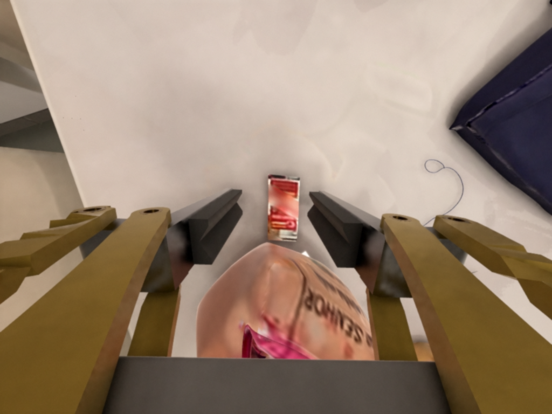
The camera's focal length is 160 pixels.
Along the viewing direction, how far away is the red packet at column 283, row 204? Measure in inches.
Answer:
6.0in.
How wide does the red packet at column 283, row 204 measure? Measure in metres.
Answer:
0.029m.
